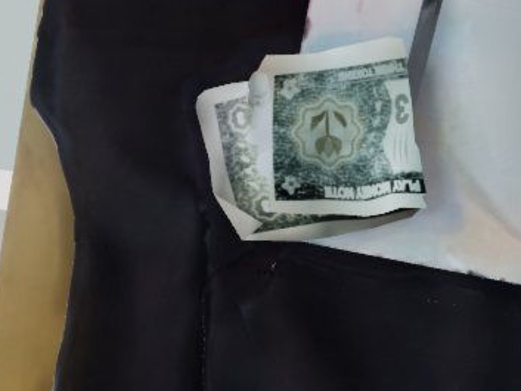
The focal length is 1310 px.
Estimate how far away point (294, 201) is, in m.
0.515
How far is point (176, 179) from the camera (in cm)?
53.6
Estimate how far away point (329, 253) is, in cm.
53.6
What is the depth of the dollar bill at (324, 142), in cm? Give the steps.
Actual size ≈ 8.7 cm
Opposite edges: (209, 159), (413, 129)
Size in pixels = sqrt((413 - 209)^2 + (159 - 129)^2) = 206 px
Distance = focal length * actual size / size in pixels = 1310 * 8.7 / 206 = 55.3 cm
